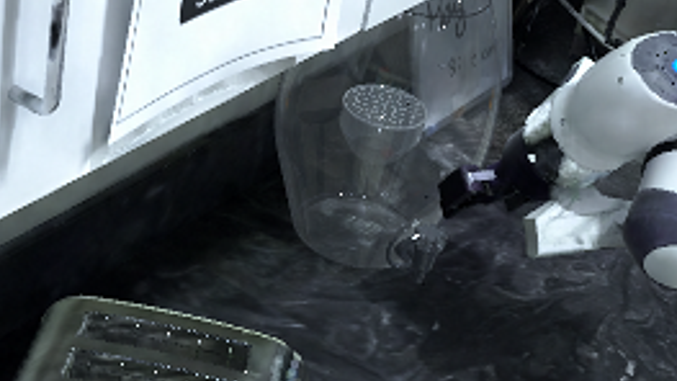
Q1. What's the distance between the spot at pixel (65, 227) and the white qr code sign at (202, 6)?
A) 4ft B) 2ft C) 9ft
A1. B

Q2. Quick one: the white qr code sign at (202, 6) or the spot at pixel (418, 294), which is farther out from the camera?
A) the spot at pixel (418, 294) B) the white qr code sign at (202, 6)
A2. A

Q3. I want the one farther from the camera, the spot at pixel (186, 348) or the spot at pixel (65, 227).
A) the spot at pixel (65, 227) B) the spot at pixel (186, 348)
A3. A

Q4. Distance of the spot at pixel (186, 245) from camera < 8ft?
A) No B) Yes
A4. B

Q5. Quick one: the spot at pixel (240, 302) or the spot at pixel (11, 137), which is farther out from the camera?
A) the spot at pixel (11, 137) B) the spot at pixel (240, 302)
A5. B

